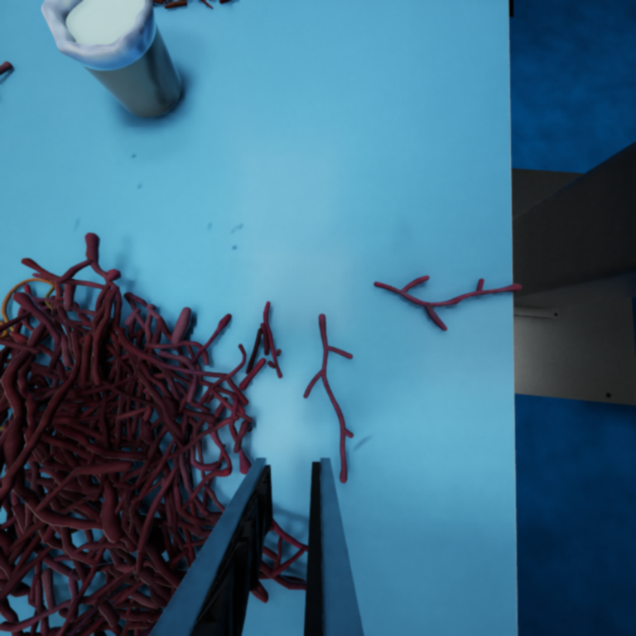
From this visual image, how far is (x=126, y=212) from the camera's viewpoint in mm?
133

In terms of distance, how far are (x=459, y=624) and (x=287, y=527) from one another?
10.2 centimetres

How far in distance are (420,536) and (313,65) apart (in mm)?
306

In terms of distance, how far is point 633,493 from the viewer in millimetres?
779

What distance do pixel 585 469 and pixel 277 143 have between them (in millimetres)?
1447

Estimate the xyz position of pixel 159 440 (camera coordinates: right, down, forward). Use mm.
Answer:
(-85, 66, 108)

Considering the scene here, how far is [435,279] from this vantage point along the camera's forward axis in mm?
125

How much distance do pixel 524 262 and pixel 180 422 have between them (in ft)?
1.640

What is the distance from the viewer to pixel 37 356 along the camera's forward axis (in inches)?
4.88

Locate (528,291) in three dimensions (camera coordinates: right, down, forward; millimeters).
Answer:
(347, -43, 331)

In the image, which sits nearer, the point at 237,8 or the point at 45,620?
the point at 45,620

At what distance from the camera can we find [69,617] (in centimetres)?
9.9

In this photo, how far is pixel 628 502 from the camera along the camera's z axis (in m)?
0.776

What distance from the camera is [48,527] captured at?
0.351ft

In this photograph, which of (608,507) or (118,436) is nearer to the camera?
(118,436)

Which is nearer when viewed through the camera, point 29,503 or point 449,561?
point 29,503

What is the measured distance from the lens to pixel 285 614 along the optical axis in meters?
0.108
